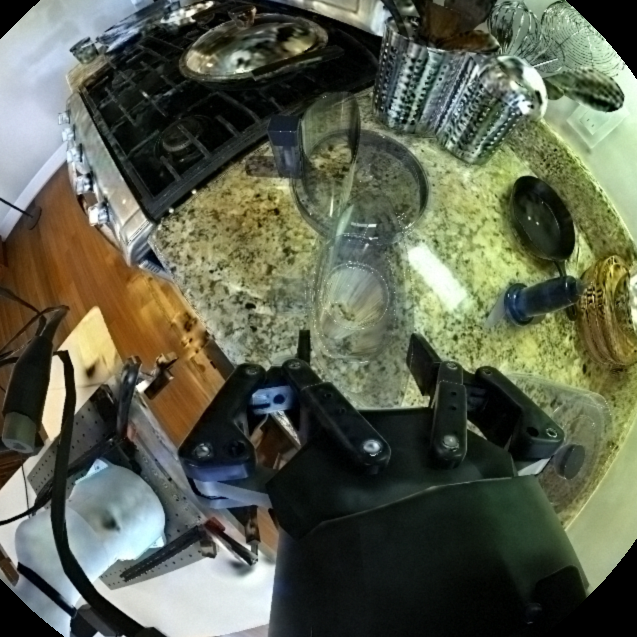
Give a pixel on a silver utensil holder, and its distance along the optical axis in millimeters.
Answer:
[391,82], 295 millimeters

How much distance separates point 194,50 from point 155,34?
1.781 feet

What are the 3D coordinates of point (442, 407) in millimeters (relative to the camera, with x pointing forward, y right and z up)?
(90, 44, -32)

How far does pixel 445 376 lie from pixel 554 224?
49.9 cm

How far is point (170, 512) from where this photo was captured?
0.33 metres

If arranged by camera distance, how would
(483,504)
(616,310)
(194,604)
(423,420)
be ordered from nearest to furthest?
(483,504) < (423,420) < (616,310) < (194,604)

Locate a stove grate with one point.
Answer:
(200,174)

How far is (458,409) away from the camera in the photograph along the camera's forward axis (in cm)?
8.8

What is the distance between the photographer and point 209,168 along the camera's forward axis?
0.36 meters

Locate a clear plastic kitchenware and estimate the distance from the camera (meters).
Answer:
(322, 129), 0.318 meters

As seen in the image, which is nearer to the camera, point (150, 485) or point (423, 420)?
point (423, 420)

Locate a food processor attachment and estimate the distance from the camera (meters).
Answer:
(361, 278), 0.181 meters

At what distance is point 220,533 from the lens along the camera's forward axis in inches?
12.19

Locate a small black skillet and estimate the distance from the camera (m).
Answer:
(528, 218), 0.366 m

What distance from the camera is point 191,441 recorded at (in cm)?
7.4

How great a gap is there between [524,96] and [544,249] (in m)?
0.30

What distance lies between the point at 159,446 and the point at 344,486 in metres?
0.42

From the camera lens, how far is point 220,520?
347 millimetres

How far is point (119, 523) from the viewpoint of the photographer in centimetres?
23.5

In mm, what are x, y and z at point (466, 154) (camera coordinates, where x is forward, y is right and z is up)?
(357, 246, 263)

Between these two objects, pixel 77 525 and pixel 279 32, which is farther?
pixel 279 32

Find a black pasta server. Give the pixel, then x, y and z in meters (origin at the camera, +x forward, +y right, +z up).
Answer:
(400, 28), at (0.232, 0.127, 0.412)

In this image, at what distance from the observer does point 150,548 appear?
0.32 m
